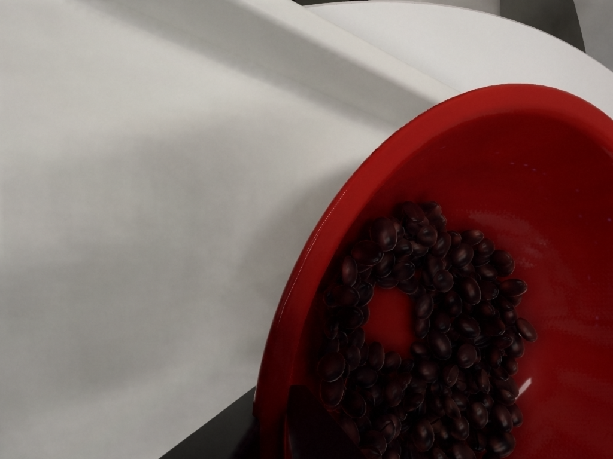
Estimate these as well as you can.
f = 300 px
Input: Compare point (3, 29) with point (381, 46): which one is closer to the camera?
Output: point (3, 29)
Input: dist point (3, 29) to point (577, 395)?
Output: 26.8 centimeters
Input: Give me the depth of point (440, 25).
Output: 18.5 centimeters
Input: I need the actual distance from point (340, 101) to point (381, 46), not the on-screen one.
Output: 5.1 centimeters
